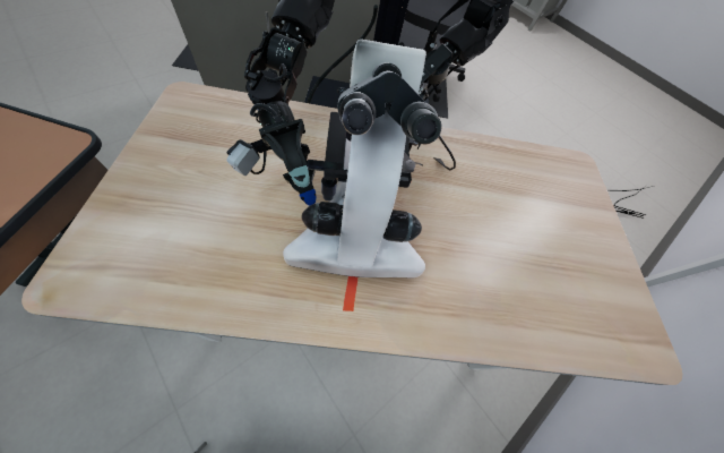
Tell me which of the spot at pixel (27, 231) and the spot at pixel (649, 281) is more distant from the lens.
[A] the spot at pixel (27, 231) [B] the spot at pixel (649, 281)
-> B
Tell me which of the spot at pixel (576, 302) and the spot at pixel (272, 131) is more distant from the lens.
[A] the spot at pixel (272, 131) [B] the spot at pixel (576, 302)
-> B
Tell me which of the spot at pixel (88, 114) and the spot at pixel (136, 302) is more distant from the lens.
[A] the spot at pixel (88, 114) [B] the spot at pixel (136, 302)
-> A
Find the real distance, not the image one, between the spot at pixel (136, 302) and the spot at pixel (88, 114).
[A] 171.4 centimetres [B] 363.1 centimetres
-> A
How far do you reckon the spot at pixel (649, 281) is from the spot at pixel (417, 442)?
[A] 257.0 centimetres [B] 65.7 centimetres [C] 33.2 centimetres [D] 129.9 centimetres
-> D
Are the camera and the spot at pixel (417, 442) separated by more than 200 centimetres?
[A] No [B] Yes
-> A
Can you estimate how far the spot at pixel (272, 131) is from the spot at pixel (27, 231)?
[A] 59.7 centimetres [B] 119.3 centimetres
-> A
